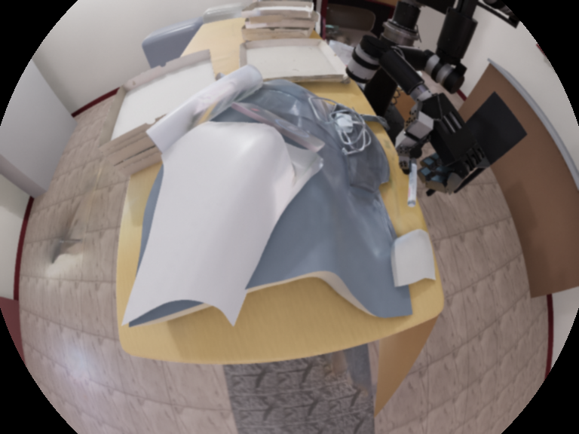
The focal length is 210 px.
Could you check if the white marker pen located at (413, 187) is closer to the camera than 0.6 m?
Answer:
Yep.
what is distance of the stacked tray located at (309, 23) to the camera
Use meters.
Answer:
Looks like 0.701 m.
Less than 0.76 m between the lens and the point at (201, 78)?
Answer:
Yep.
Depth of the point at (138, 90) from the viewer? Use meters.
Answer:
About 0.490 m from the camera.
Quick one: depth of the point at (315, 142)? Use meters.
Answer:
Estimated at 0.315 m.
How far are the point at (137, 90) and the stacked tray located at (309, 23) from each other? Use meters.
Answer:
Just about 0.822 m.
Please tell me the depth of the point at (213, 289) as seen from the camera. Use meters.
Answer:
I'd say 0.232 m.
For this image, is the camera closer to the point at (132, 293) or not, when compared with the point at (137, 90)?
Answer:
Yep.
